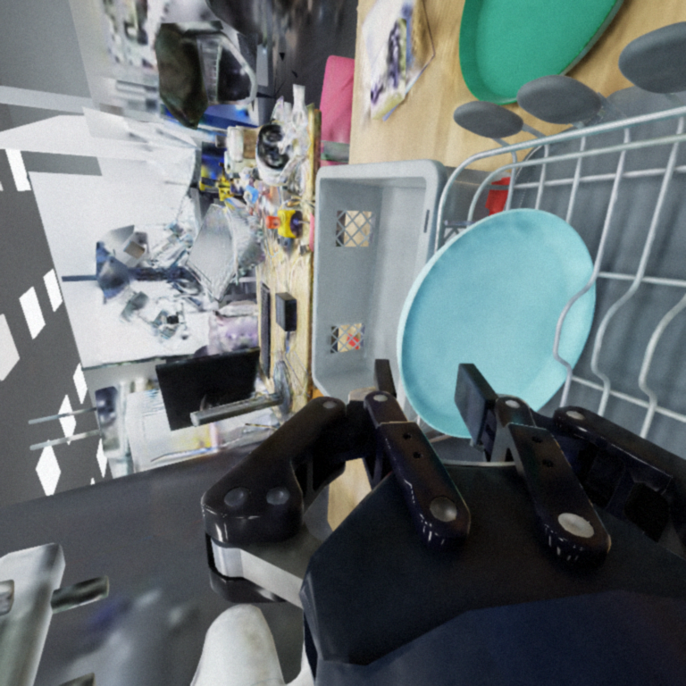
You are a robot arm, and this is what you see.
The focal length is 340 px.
how do i move the hand so it points straight at the spot at pixel (650, 395), left/right and up/down
Report lengths in inches. Count right and down as positive. +6.9, +1.7
How far from the tips of my gripper is the spot at pixel (615, 250)? Report lengths in inches. 9.3
Gripper needs to go left or right to reach the spot at pixel (685, 391)? right
What is the forward (approach-axis) distance from the jaw tips to the spot at pixel (650, 395)? Report lengths in inches. 2.7
What's the z-distance of the spot at pixel (685, 391) from the camera? Report lengths in inches. 9.8
